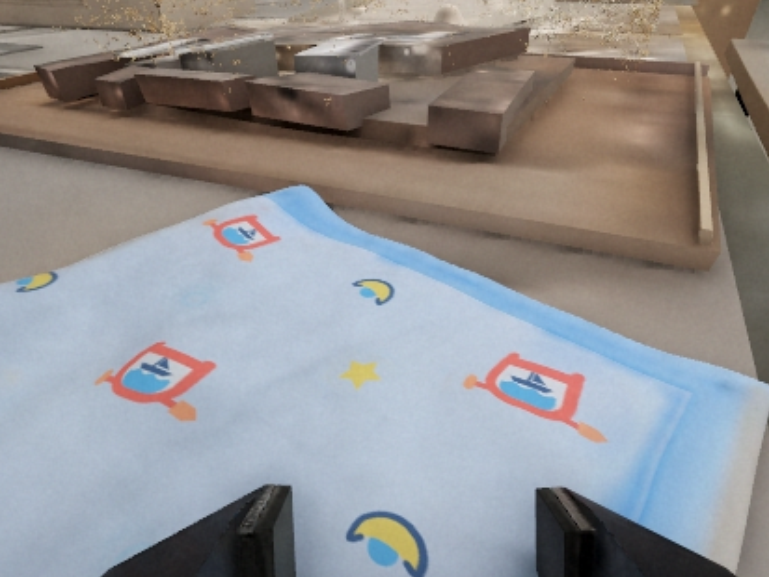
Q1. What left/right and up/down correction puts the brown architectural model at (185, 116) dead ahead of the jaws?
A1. 191 mm left and 203 mm up

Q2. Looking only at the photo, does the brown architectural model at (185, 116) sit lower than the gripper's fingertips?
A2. no

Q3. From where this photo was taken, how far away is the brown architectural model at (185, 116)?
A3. approx. 397 mm

